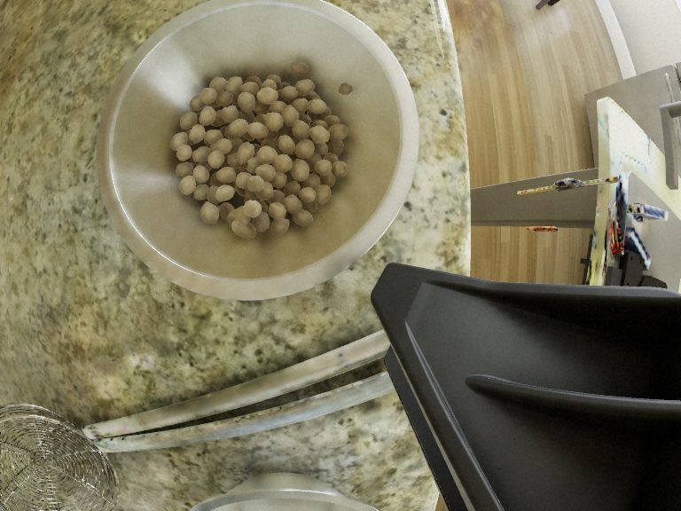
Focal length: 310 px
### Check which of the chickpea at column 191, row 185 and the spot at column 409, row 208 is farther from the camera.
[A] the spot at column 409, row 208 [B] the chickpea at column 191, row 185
A

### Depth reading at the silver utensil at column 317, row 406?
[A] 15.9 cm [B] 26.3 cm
A

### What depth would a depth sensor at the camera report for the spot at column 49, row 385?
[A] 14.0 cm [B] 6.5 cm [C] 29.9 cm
A

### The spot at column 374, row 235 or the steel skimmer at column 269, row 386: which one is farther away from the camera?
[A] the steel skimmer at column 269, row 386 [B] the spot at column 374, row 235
A

